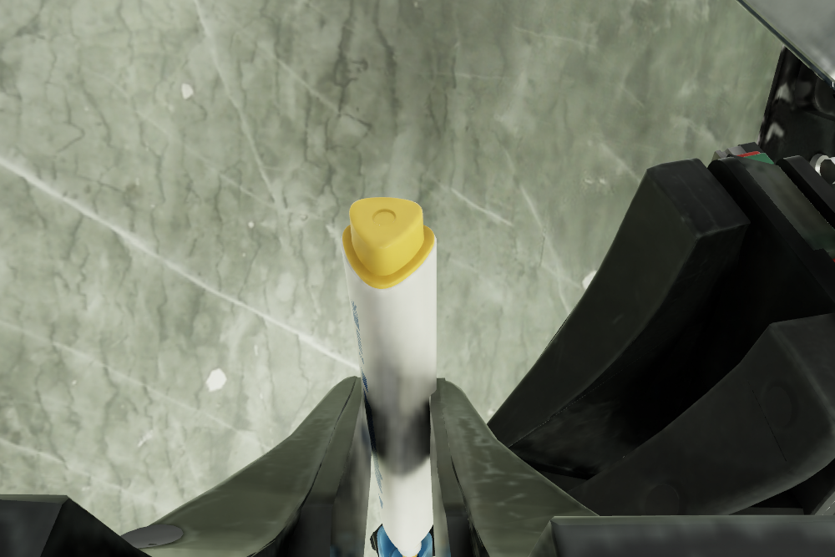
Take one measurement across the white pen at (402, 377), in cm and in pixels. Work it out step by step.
Actual span ≈ 1.3 cm
Endpoints: (360, 377), (436, 377)
Apparent span = 436 − 360 = 76 px
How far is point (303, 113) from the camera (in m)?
0.266
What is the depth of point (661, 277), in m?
0.153
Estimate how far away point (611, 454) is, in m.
0.198
